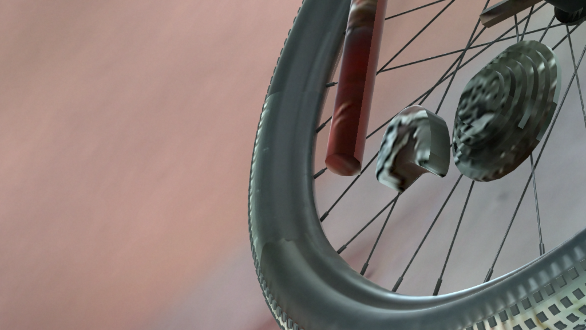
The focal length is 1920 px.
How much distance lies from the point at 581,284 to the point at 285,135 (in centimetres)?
49.6

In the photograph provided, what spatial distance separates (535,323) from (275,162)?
446 millimetres

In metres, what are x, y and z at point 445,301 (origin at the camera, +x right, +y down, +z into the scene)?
(0.112, 0.099, 1.407)

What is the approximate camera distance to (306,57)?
1.779m

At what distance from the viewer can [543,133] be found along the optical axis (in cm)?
140.9

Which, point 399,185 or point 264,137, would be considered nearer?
point 399,185

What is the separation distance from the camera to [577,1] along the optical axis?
1538 mm

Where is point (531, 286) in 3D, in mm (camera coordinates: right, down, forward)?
(162, 82, 1307)

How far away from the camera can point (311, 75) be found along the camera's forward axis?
176.3cm

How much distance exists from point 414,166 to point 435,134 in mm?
33

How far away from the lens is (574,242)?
129.5 cm

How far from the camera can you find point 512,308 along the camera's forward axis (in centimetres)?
131.4

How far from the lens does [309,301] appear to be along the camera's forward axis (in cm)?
152.3

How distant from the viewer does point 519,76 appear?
4.696 ft

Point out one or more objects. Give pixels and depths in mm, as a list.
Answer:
- large black bike wheel (294, 271): 1568 mm
- dark hexagonal rod (492, 19): 1511 mm
- dark red tube (353, 129): 1600 mm
- dark grey gear cassette (514, 120): 1421 mm

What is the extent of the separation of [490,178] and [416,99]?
0.221 m

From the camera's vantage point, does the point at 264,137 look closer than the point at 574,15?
No
